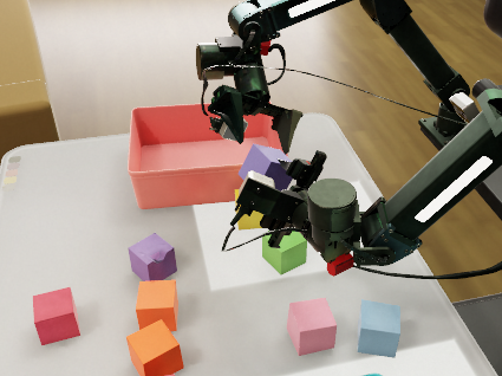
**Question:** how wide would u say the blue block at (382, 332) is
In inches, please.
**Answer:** 2.6 inches

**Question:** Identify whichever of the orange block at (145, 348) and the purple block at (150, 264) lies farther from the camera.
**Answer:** the purple block

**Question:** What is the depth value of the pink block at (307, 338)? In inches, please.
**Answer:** 34.7 inches

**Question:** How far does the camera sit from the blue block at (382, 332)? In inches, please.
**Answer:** 34.5 inches

